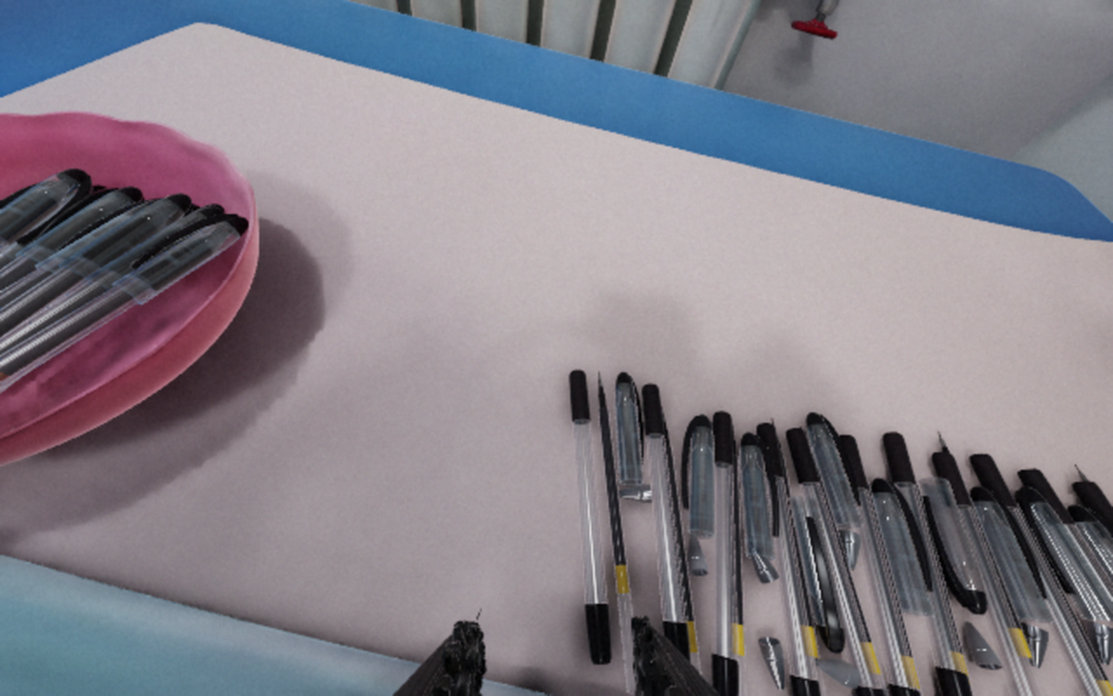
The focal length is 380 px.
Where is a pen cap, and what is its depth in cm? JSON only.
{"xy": [698, 515], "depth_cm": 17.0}
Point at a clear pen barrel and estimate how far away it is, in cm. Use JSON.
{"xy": [578, 378], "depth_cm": 20.2}
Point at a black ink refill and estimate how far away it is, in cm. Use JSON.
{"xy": [738, 588], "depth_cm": 16.1}
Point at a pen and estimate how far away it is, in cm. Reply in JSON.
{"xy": [91, 293], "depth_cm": 15.7}
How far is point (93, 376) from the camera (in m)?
0.164
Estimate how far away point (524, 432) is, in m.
0.193
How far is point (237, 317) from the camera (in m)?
0.206
